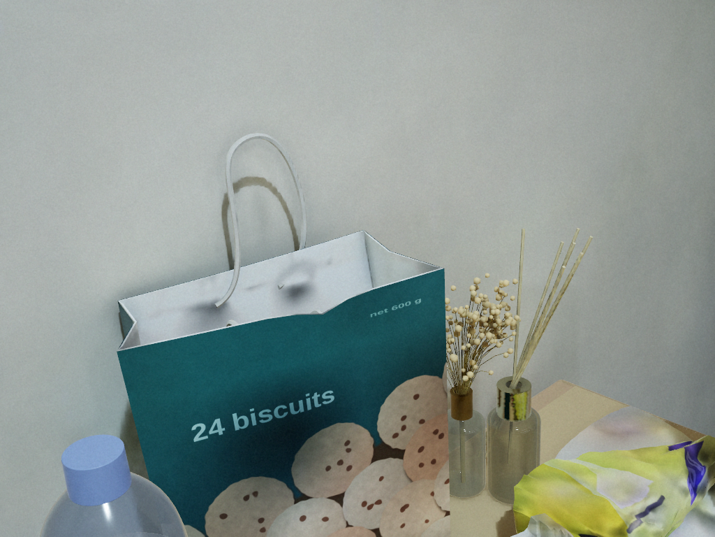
Say how far the teal paper bag at <344, 344> is from the reed diffuser at <524, 426>. [inches] Answer: 9.6 in
Is the reed diffuser at <524, 426> farther from the camera than the teal paper bag at <344, 344>, or is it the other way around? Answer: the reed diffuser
What's the spatial distance between the spot at <150, 184> and the spot at <184, 348> in inches? Answer: 4.9 in
In terms of depth, which comes first from the camera: the spot at <184, 348> or the spot at <672, 338>? Answer: the spot at <184, 348>
Checking: how far is the spot at <399, 398> from the spot at <672, 338> in inches? Answer: 28.8 in
How far off is the spot at <230, 312> from whoever took this picture in inches? Answer: 25.6 in
